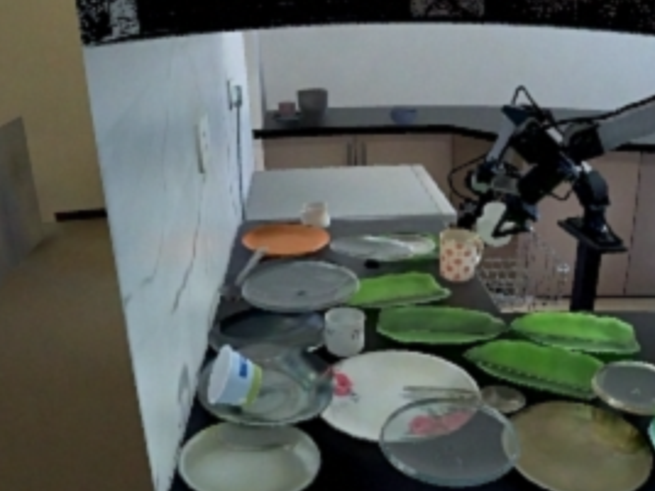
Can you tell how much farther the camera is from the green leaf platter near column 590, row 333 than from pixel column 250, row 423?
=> The green leaf platter near column 590, row 333 is 11.8in farther back.
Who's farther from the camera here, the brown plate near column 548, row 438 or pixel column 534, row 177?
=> Farther: pixel column 534, row 177
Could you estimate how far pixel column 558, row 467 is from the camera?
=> Depth: 35.0in.
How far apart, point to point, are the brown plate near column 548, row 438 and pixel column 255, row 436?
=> Somewhere around 16.9in.
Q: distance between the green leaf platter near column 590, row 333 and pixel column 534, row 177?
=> Best guess: 12.1in.
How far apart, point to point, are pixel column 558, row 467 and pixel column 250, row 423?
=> 17.3in or so.
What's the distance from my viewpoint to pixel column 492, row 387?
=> 41.6in or so.
